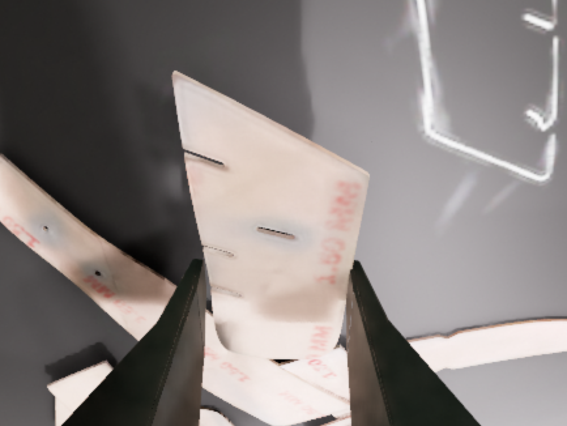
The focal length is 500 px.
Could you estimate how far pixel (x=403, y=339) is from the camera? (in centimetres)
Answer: 10.7 centimetres.
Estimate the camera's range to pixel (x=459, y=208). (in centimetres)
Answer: 17.2 centimetres.
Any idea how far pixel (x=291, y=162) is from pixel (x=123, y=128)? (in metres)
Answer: 0.067 metres.
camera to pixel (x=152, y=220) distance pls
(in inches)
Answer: 6.7 inches.
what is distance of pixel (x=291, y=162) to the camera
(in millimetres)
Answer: 110 millimetres.
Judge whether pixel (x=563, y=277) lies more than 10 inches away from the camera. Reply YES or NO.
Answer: NO.
